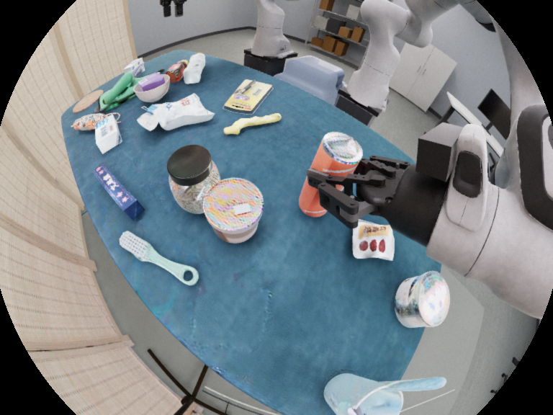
Using depth, how far is the white bag at (171, 120) from the jar at (191, 194)?
A. 40.4 centimetres
B. 25.4 centimetres
C. 16.0 centimetres
D. 10.0 centimetres
B.
What depth would a depth sensor at the camera report for pixel (230, 358)?
A. 22.2 centimetres
B. 13.7 centimetres
A.
The jar at (191, 194) is how far from the camera?
A. 38.2 centimetres
B. 26.0 centimetres
B.
Could you estimate how far the white bag at (171, 120) is from the camera?
A. 9.1 centimetres
B. 38.6 centimetres
C. 23.8 centimetres
D. 14.7 centimetres
B.
